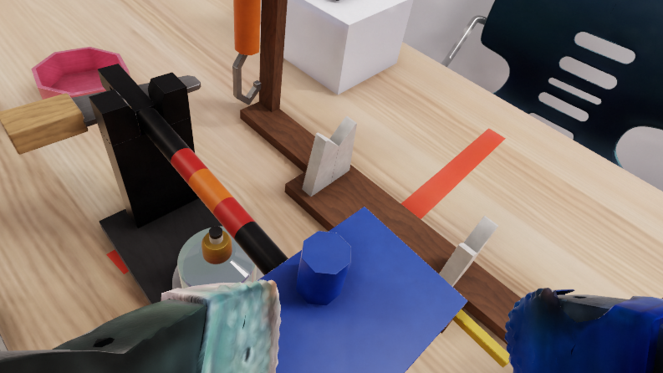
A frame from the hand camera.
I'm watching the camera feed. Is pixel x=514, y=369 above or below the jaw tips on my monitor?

Below.

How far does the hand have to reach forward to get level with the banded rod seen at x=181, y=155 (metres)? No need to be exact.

0.11

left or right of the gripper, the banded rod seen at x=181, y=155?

left

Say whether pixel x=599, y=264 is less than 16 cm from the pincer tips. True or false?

False.

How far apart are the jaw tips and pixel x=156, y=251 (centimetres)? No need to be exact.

21

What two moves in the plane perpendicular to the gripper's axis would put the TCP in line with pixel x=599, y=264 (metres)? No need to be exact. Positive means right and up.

(0.19, -0.07)

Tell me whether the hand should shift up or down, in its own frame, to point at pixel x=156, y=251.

down

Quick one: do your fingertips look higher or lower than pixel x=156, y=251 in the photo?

Lower.

